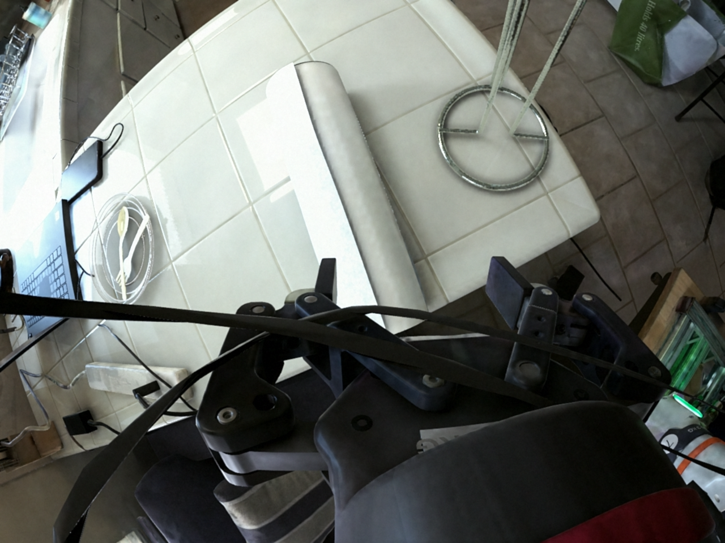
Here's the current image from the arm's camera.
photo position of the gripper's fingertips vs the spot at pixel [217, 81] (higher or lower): lower
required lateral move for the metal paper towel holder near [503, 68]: right
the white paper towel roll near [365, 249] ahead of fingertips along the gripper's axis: 10 cm
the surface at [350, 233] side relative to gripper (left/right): left
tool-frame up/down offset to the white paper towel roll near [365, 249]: 3 cm down
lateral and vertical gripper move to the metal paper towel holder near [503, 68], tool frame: 8 cm right and 12 cm up
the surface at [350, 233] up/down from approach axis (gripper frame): 2 cm down
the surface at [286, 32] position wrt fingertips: 12 cm left, 21 cm up and 33 cm forward
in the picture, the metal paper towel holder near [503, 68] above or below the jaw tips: above
